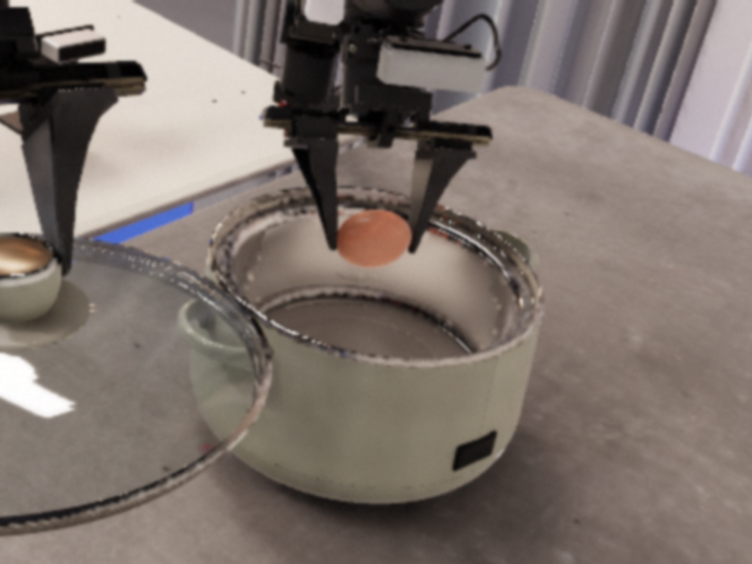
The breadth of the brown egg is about 5 centimeters.
